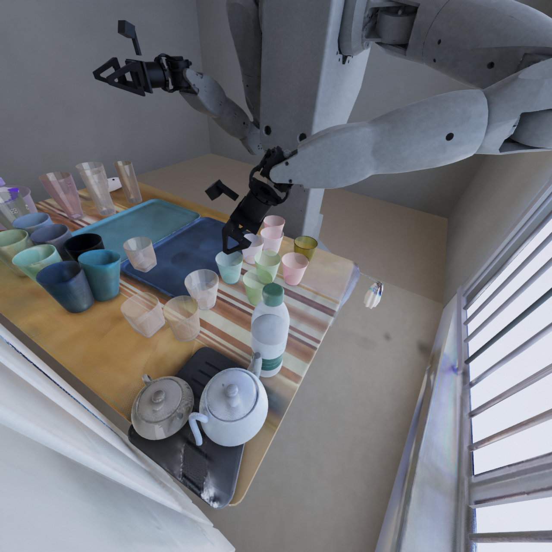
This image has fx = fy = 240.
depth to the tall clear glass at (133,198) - 962 mm
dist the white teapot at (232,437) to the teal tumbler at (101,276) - 460 mm
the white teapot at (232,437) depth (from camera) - 337 mm
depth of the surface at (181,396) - 381 mm
